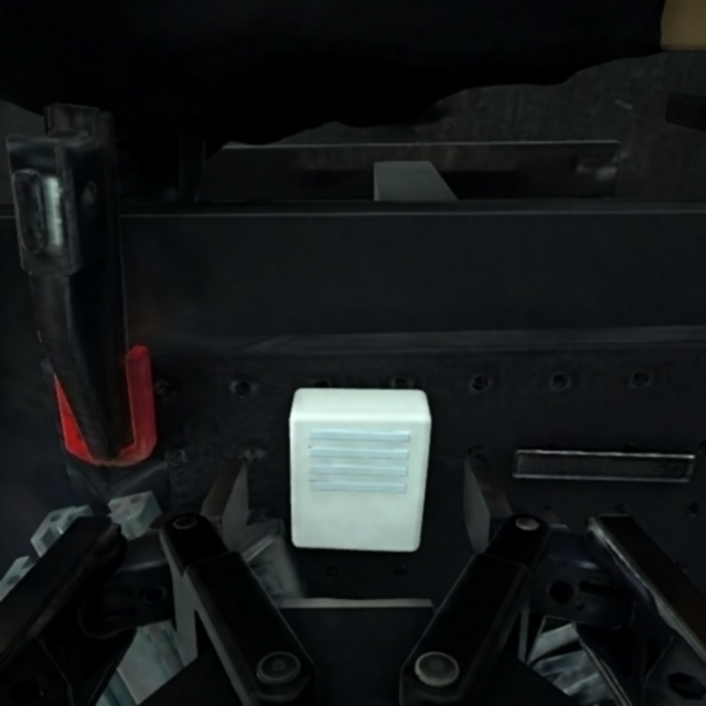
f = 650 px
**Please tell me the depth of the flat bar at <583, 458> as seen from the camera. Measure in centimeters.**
approximately 21.2 cm

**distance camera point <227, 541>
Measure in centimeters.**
approximately 16.8 cm

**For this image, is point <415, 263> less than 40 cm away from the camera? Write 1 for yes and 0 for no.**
1

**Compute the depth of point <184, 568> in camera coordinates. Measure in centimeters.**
approximately 13.6 cm

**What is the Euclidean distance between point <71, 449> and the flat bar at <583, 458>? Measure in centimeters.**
approximately 16.6 cm

